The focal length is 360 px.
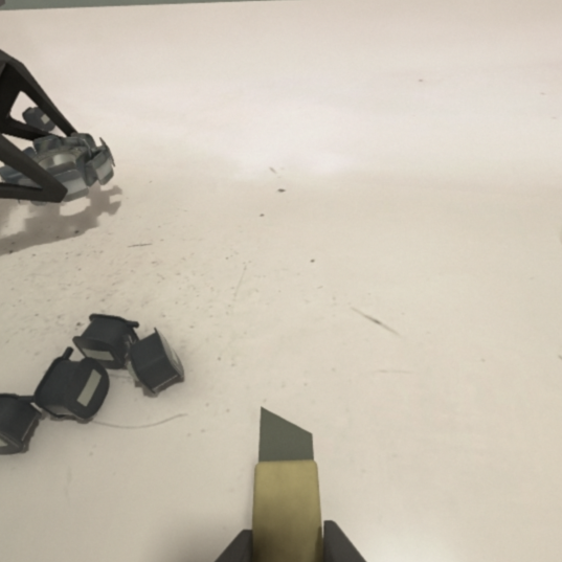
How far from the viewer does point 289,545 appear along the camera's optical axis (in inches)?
4.08

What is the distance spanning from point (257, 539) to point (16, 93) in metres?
0.378

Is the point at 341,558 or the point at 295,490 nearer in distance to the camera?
the point at 341,558

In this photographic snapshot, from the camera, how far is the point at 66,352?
0.221 metres

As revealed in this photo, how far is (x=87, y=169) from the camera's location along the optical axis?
0.307m

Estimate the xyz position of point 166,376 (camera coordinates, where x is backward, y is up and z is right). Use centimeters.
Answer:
(-21.6, -5.3, -6.5)

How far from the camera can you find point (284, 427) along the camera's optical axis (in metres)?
0.129

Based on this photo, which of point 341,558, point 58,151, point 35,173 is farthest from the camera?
point 58,151

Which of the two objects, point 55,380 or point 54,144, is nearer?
point 55,380

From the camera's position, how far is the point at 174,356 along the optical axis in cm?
22.0

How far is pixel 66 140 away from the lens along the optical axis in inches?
12.88

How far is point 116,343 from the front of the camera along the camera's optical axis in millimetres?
224

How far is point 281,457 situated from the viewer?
0.401ft

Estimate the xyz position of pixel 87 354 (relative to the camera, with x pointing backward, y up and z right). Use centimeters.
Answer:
(-23.1, -4.3, -11.7)

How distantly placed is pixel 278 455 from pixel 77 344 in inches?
6.31

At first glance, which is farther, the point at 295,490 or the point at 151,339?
the point at 151,339

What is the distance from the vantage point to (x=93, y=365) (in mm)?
218

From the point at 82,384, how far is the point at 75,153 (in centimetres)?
21.6

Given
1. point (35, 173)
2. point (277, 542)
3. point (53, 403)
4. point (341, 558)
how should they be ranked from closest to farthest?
point (341, 558), point (277, 542), point (53, 403), point (35, 173)

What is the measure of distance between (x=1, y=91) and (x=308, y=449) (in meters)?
0.374

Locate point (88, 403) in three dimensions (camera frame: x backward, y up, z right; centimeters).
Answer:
(-21.4, -6.7, -10.7)

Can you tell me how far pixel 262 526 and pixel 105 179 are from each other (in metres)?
0.297
